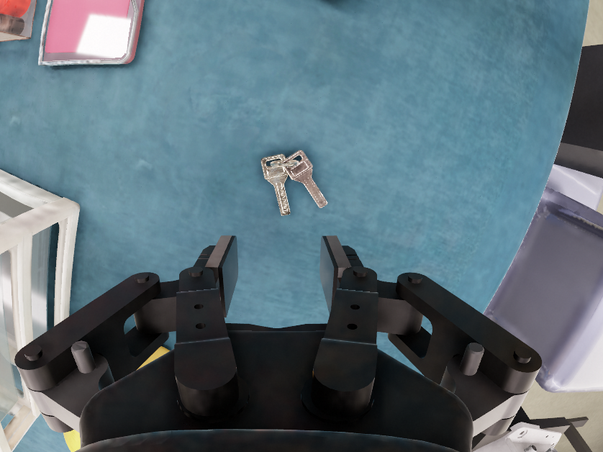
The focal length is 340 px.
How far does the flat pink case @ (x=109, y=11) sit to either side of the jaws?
left: 119 mm
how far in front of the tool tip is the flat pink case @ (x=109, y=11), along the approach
80 mm
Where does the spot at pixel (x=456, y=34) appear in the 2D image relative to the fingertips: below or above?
above
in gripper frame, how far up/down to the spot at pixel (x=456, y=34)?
up: 132 mm
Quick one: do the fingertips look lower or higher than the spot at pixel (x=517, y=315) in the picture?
higher
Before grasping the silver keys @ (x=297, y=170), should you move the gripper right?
yes
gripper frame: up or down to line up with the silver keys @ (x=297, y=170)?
up
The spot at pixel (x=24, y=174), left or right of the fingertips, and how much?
left: 220 mm
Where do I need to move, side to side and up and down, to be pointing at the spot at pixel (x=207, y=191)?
left: 52 mm, up: 11 mm
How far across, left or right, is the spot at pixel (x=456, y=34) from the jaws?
right: 129 mm
